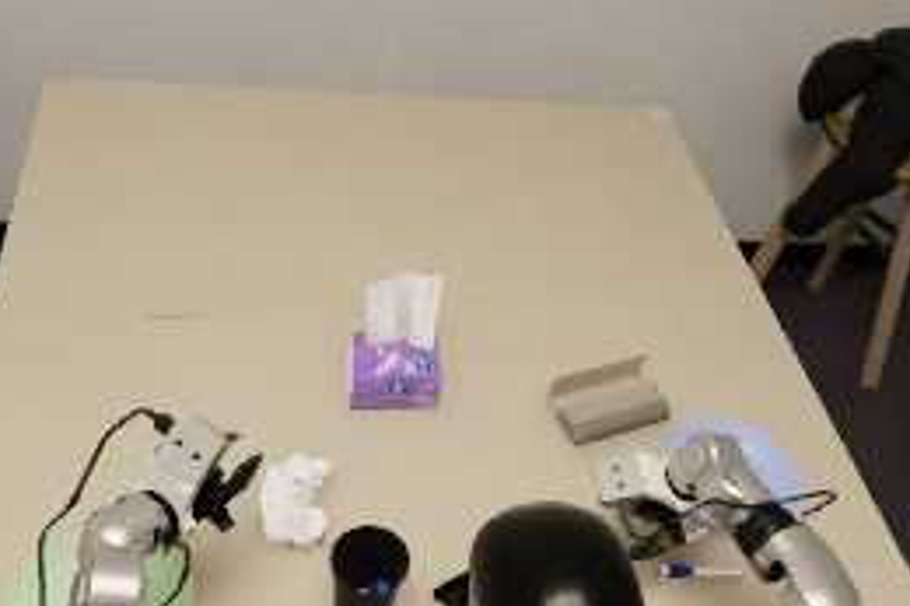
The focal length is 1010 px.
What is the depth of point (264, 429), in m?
1.285
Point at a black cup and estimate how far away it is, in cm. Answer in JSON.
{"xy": [355, 558], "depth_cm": 109.6}
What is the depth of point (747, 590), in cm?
124.1
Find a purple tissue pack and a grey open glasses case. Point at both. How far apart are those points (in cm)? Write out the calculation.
Purple tissue pack: pixel (407, 338), depth ≈ 134.1 cm
Grey open glasses case: pixel (617, 418), depth ≈ 136.2 cm
Gap across the image ≈ 30.1 cm
Depth gap = 136.2 - 134.1 = 2.1 cm
Distance = √(gap across the image² + depth gap²) = √(30.1² + 2.1²) = 30.2 cm
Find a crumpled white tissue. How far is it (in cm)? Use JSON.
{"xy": [288, 492], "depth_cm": 116.7}
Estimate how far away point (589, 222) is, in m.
1.701
